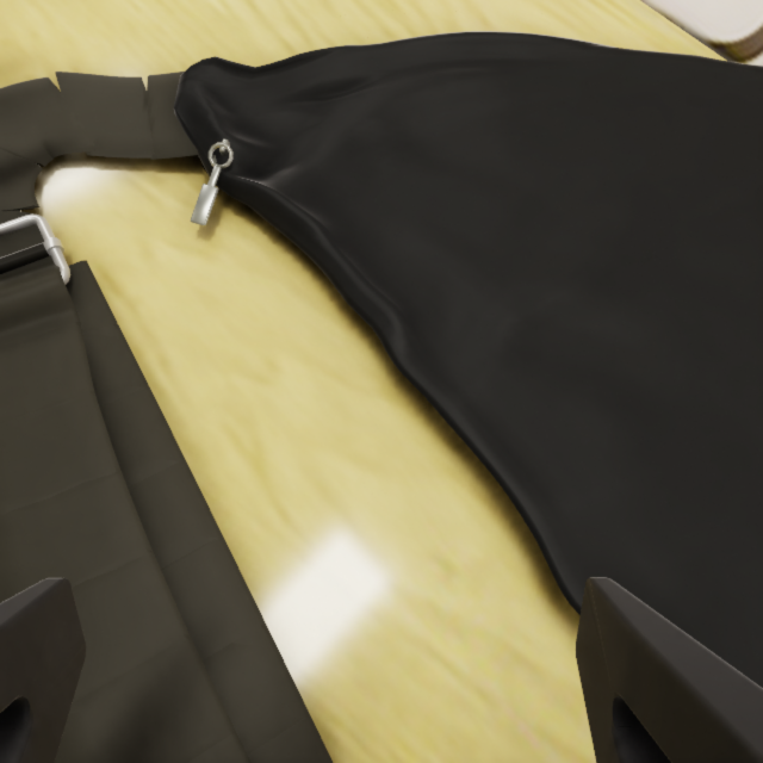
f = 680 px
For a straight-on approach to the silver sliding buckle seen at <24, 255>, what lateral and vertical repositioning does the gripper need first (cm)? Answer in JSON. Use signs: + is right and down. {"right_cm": -9.8, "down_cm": -1.7}
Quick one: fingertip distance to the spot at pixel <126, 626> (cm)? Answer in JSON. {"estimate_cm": 9.3}
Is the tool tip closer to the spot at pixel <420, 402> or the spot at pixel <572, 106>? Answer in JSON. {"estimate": "spot at pixel <420, 402>"}
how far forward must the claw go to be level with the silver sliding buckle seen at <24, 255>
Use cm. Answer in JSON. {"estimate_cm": 12.5}
